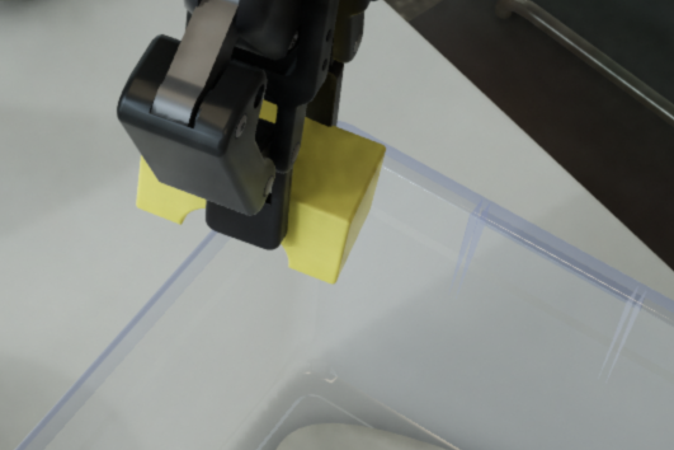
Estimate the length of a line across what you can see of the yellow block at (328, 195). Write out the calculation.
Real size ≈ 4.1 cm
Opposite edges: (308, 274), (346, 130)
Size in the image = √((346 − 308)² + (274 − 130)²) = 149 px
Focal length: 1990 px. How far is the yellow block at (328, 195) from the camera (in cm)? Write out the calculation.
Distance from the camera = focal length × real size ÷ size in the image = 1990 × 4.1 ÷ 149 = 54.8 cm
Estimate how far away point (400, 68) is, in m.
0.868
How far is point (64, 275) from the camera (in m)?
0.797
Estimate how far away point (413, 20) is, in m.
1.307
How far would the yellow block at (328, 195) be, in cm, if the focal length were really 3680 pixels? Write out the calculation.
Distance from the camera = focal length × real size ÷ size in the image = 3680 × 4.1 ÷ 149 = 101.3 cm
